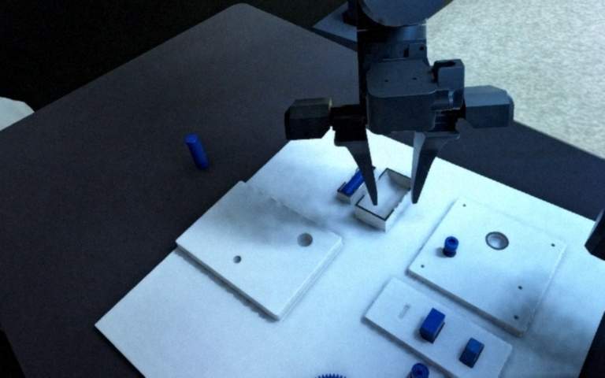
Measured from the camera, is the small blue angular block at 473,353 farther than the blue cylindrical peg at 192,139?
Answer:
No.
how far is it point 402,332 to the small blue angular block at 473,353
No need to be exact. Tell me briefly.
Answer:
Roughly 0.06 m.
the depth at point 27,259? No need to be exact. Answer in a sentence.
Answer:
The camera is 0.51 m from point 27,259.
